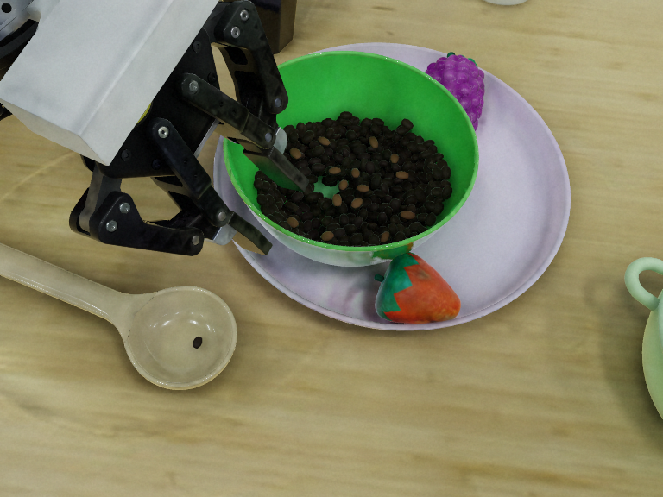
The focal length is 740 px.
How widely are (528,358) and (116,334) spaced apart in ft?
0.846

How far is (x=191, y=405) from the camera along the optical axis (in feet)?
1.426

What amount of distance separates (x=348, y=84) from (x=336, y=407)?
222 millimetres

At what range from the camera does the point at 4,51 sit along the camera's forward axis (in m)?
0.273

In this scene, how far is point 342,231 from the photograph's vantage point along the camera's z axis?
47.9 centimetres

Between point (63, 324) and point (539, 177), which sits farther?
point (539, 177)

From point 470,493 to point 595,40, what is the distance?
0.401 metres

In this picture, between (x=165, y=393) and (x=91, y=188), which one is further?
(x=165, y=393)

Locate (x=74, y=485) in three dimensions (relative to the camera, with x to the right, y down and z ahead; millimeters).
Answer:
(-142, 131, 407)

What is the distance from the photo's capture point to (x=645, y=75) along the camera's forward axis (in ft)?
1.973

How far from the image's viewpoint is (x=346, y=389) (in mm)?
446

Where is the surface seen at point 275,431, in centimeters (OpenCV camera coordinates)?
(-3.2, 10.7, 43.0)

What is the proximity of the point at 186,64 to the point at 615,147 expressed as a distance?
0.357 meters

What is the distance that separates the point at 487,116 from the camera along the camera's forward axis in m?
0.564

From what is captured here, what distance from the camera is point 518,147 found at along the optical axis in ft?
1.804

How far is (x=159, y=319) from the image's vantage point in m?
0.455

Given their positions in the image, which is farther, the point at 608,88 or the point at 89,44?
the point at 608,88

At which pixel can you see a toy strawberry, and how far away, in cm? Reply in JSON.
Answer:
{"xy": [407, 272], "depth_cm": 43.6}

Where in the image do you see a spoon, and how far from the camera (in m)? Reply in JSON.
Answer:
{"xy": [146, 336], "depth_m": 0.448}
